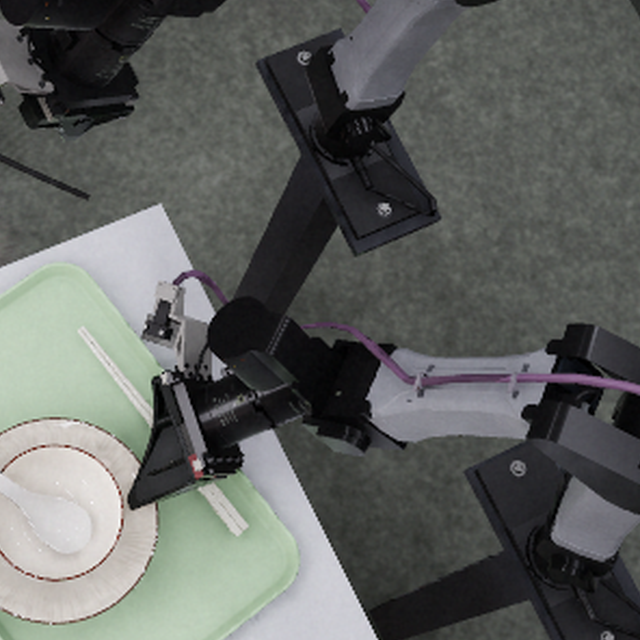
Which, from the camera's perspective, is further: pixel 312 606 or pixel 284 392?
pixel 312 606

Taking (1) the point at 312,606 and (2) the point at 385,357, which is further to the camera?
(1) the point at 312,606

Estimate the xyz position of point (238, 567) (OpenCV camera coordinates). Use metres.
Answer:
(-0.074, 0.227, 1.348)

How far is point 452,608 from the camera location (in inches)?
66.79

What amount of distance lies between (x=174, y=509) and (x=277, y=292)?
0.573 meters

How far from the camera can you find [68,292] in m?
1.391

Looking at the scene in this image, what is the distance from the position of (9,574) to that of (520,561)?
47.8 centimetres

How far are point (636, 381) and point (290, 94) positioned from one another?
0.583m

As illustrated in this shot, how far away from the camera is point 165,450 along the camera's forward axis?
128.1 cm

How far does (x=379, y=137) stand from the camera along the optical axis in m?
1.382

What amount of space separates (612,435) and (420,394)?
16.3cm

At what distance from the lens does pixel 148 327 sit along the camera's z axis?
1.277 m

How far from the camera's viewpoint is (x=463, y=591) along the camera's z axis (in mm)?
1638

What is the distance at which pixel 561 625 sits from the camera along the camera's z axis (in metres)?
1.380

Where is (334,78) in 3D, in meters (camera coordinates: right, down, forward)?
(0.012, -0.217, 1.337)

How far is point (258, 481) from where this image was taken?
4.522 ft

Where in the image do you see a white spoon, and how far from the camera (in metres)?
(72,528), 1.273 metres
